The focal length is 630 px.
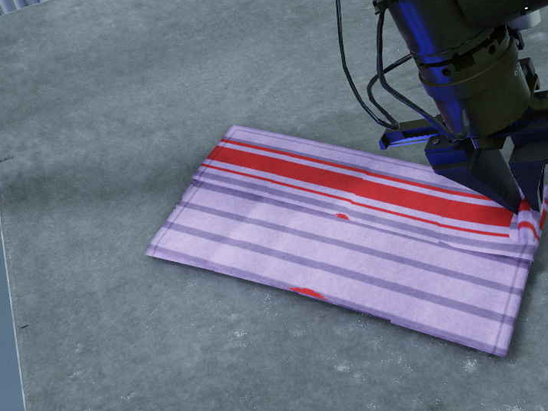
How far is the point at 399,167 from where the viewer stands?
54.3 centimetres

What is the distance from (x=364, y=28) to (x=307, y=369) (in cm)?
43.7

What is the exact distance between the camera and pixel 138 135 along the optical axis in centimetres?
64.2

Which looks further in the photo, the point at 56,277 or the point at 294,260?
the point at 56,277

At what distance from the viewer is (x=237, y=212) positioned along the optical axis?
0.530m

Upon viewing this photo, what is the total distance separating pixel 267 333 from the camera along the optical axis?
45.9 cm

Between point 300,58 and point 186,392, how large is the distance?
406 millimetres

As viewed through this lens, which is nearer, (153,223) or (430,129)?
(430,129)

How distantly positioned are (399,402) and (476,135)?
180 mm

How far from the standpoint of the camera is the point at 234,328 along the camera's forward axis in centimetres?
46.6

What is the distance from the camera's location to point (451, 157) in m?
0.437

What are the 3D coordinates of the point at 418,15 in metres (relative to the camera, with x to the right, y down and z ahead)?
(0.082, -0.108, 0.361)

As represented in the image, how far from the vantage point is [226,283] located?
49.6cm

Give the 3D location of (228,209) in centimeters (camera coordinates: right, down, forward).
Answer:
(-3.8, 0.3, 53.4)

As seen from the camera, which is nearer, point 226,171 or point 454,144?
point 454,144

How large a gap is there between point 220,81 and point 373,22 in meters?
0.194

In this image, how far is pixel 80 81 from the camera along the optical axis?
726 millimetres
